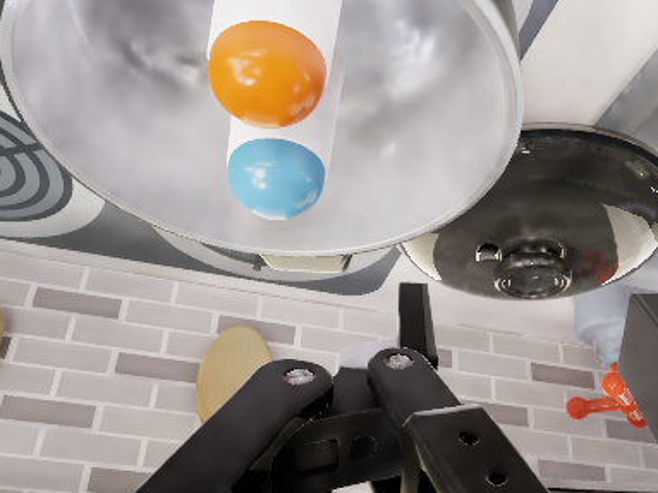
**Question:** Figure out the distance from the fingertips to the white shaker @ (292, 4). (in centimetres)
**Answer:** About 9.2 centimetres

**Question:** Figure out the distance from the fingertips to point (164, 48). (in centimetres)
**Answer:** About 14.4 centimetres

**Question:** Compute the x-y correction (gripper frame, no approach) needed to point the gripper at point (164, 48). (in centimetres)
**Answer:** Left: 10.6 centimetres, up: 5.8 centimetres

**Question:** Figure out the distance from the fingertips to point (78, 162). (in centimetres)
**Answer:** About 12.6 centimetres

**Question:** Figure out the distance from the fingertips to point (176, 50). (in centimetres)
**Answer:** About 14.2 centimetres

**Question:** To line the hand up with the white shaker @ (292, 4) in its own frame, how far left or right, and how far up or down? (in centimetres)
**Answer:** Left: 5.5 centimetres, up: 7.2 centimetres

